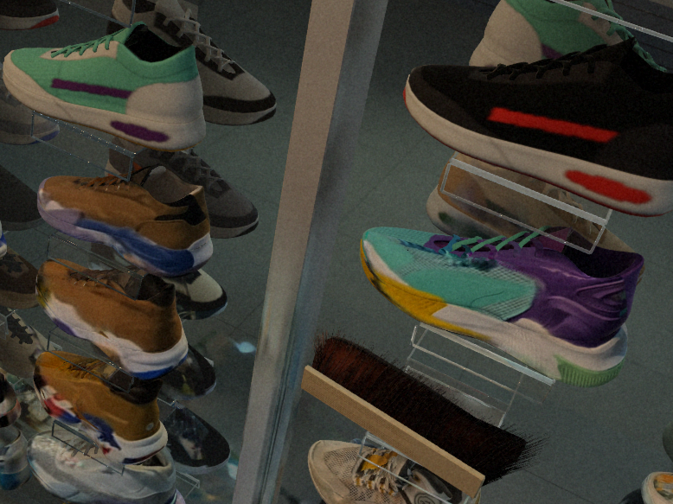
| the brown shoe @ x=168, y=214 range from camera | 0.864 meters |
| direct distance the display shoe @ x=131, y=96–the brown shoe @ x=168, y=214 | 0.138 meters |
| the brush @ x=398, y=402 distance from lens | 0.792 meters |
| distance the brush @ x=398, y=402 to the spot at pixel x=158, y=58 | 0.437 meters |
